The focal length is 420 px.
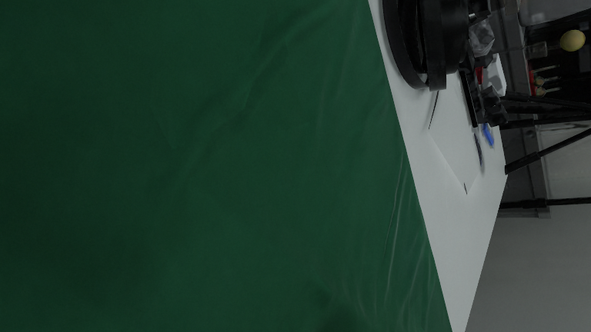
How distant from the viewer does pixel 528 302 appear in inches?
63.76

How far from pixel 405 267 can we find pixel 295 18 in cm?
36.2

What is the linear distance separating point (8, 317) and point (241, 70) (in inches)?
8.68

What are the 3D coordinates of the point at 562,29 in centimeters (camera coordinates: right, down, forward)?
(95.8, -48.9, 151.8)

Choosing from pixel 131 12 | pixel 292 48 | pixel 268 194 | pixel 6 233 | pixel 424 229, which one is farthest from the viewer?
pixel 424 229

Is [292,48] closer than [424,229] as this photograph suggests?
Yes

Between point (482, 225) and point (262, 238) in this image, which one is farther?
point (482, 225)

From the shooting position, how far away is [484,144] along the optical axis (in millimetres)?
1164

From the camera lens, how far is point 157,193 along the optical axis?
260 mm

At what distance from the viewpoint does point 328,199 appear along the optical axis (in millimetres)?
428

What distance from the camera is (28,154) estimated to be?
8.10 inches

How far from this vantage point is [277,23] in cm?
37.9

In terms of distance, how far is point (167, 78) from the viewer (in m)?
0.28

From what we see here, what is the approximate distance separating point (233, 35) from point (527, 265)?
1817mm

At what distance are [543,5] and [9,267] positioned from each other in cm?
166.8

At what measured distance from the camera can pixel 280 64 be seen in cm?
37.3

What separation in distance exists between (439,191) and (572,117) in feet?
2.44

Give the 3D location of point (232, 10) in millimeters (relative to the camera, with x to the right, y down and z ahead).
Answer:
(-49, -123, 334)

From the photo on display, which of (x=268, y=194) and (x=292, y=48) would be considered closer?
(x=268, y=194)

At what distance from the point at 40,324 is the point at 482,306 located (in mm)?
1781

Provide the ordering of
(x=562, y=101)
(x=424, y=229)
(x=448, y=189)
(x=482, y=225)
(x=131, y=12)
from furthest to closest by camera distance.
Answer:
(x=562, y=101), (x=482, y=225), (x=448, y=189), (x=424, y=229), (x=131, y=12)

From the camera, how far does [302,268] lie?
0.37 m

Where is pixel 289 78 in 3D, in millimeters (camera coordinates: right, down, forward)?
(-5, -79, 385)
